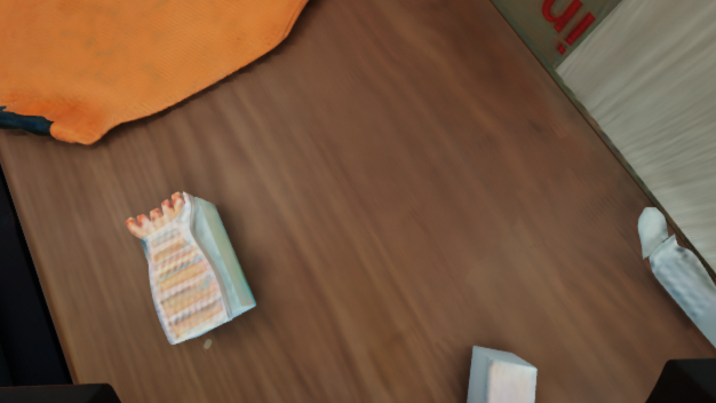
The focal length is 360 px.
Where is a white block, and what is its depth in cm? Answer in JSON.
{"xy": [197, 285], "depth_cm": 18.1}
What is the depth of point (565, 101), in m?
0.23
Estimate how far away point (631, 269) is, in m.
0.20
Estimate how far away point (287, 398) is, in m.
0.19
